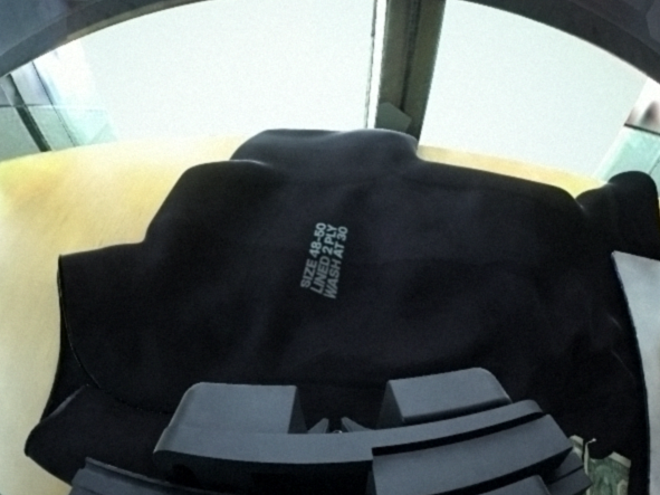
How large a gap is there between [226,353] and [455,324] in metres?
0.146

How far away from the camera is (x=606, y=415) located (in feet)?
0.462

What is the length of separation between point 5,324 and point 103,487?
348mm

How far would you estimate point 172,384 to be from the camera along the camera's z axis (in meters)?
0.154

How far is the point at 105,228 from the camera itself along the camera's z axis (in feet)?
0.836

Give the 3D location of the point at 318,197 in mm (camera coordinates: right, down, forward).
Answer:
(-9, -39, 238)

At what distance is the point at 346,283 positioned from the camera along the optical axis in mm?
207

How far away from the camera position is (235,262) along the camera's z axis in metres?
0.200

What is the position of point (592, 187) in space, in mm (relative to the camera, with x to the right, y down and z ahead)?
(362, -80, 306)

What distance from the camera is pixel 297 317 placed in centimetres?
18.8

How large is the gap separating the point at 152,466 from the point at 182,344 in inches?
3.09

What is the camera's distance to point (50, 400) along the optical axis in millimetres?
142

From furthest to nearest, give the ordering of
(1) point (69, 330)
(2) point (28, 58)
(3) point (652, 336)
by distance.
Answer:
(2) point (28, 58) → (3) point (652, 336) → (1) point (69, 330)

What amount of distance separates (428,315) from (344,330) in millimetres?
56

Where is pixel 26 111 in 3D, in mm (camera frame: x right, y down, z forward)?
(-934, -415, 534)

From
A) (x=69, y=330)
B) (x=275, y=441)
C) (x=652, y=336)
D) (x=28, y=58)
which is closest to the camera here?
(x=275, y=441)

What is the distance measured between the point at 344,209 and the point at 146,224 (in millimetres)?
190

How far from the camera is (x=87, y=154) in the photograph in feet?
1.093

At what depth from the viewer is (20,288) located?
0.208 m

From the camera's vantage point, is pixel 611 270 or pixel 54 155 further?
pixel 54 155

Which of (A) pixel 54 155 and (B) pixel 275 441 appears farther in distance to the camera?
(A) pixel 54 155

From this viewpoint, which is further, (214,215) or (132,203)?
(132,203)

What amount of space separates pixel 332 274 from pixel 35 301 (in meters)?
0.300
